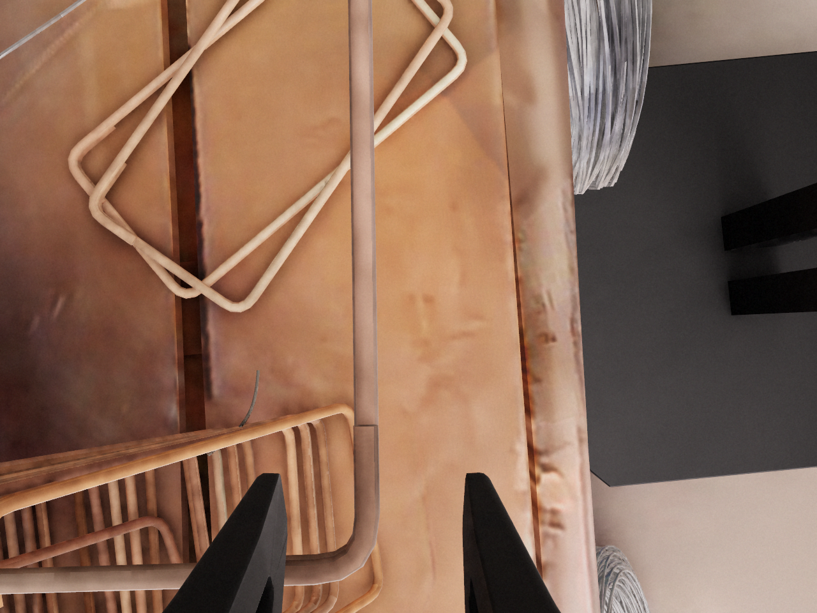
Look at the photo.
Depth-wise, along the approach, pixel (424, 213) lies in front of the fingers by 28cm.
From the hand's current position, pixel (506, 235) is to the right.
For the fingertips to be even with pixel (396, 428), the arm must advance 21cm.
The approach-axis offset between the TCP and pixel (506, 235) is 27cm.
